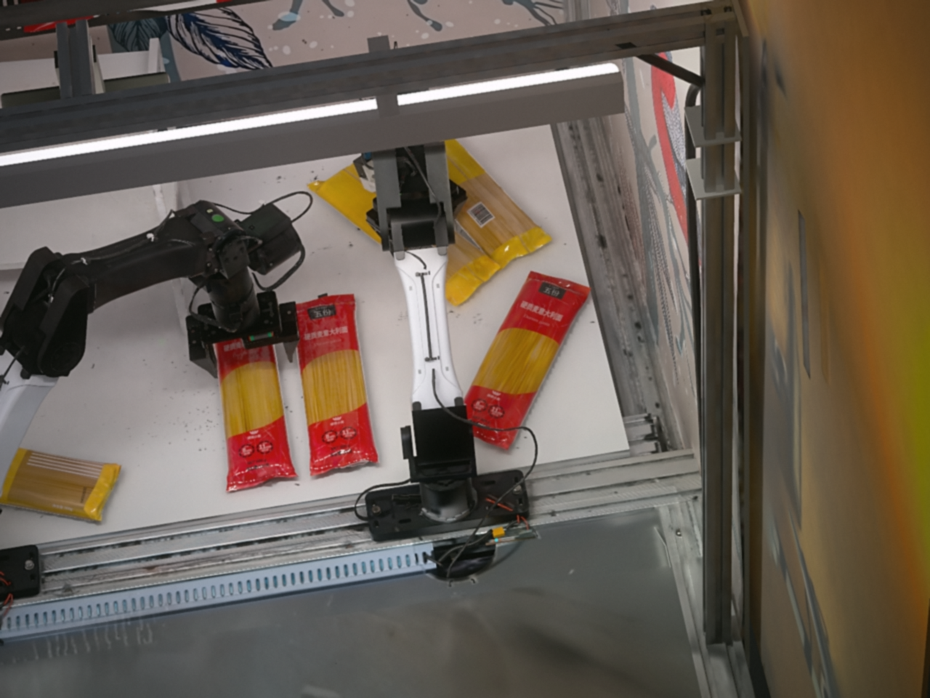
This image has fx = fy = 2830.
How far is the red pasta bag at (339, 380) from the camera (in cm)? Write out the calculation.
True size: about 8.3 cm
Opposite edges: (301, 387), (364, 377)
Size in pixels = sqrt((364 - 301)^2 + (387 - 377)^2) = 64 px
Distance = focal length * true size / size in pixels = 2830 * 8.3 / 64 = 367.0 cm
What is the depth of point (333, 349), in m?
3.697
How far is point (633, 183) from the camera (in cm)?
370.3
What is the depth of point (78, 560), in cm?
352.6
